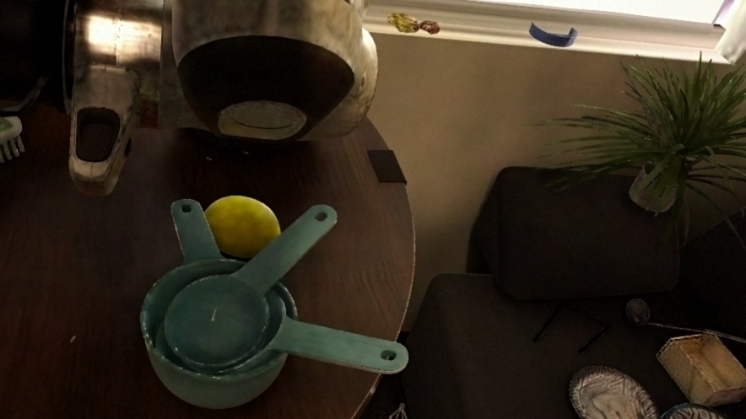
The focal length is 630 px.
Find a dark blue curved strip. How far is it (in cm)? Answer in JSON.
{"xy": [562, 38], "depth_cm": 135.9}
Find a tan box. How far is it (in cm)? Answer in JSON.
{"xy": [695, 369], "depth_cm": 128.8}
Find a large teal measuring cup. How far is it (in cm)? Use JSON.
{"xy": [234, 388], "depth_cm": 35.1}
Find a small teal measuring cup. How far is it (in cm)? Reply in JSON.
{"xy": [210, 306], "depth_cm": 40.7}
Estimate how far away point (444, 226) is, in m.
1.712
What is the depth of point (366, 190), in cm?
57.2
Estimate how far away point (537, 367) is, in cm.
131.5
